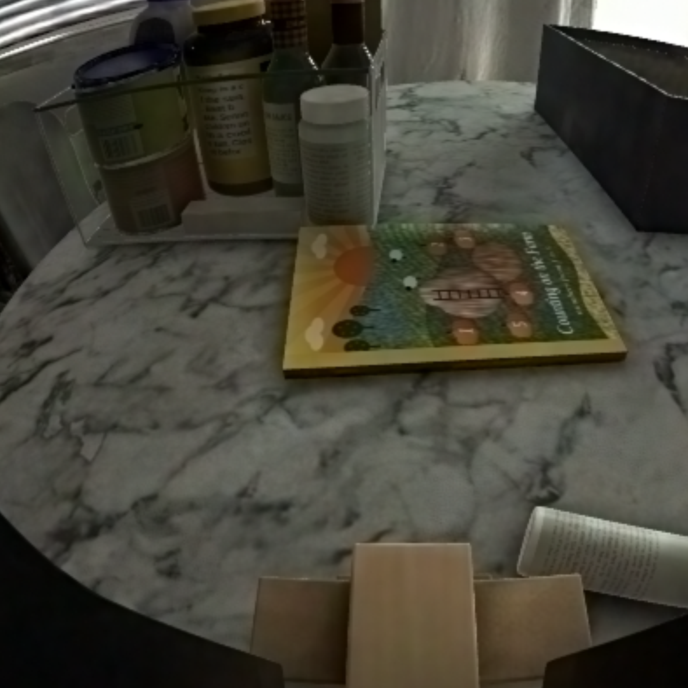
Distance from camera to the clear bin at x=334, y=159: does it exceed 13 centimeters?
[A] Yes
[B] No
A
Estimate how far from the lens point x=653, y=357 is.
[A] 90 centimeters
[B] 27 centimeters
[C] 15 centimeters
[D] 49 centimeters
B
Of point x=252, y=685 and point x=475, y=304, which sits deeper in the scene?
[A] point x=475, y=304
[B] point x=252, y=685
A
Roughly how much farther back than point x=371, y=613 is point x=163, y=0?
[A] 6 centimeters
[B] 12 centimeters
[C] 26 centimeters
C
